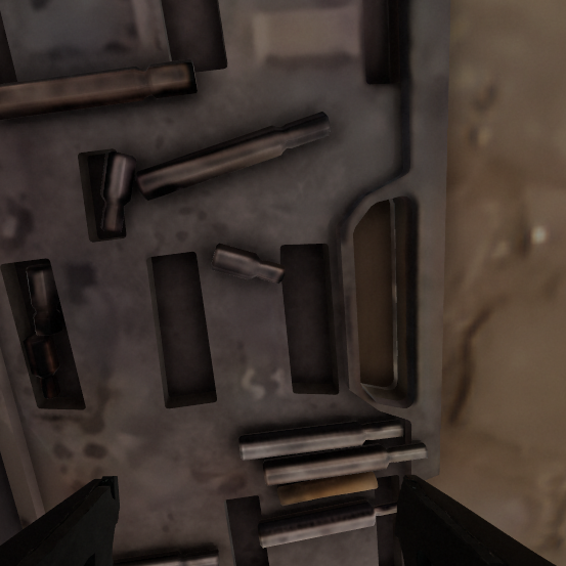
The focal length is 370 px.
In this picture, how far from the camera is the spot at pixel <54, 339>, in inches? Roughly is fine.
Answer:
approximately 6 inches
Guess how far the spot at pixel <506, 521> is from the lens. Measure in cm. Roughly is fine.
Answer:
approximately 22 centimetres
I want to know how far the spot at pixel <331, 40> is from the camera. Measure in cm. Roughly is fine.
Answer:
approximately 14 centimetres
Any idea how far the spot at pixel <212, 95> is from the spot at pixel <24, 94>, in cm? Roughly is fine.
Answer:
approximately 6 centimetres
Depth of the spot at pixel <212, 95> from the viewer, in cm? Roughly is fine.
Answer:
approximately 14 centimetres
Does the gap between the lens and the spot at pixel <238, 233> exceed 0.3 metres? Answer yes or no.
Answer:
no
